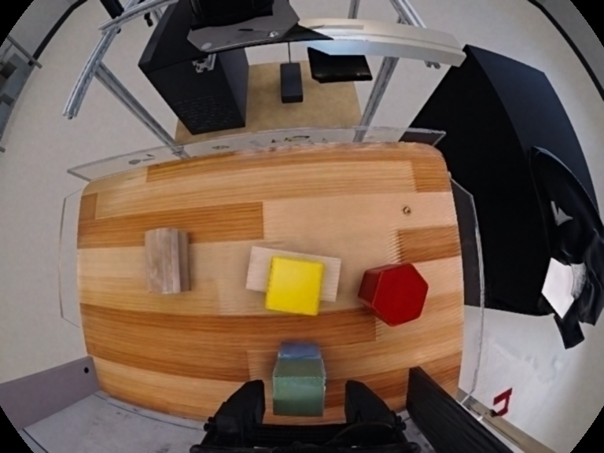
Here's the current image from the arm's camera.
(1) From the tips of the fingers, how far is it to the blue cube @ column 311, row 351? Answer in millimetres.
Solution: Distance is 33 mm.
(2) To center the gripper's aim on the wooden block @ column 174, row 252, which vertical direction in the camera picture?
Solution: Up, as the camera sees it.
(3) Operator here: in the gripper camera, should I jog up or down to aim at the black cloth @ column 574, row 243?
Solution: Move the hand up.
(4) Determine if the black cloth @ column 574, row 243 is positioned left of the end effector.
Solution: No
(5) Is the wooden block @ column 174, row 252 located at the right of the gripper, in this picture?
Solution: No
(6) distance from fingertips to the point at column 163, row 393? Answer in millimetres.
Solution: 147 mm, roughly.
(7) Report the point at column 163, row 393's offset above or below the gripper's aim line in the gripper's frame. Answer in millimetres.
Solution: Move 44 mm down.
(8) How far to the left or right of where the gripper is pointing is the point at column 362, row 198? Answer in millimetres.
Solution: Roughly 49 mm to the right.
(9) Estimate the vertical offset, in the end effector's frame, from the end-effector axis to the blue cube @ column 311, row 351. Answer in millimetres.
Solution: Move the gripper 25 mm up.
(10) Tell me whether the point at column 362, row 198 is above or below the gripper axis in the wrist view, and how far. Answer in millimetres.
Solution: Approximately 140 mm up.
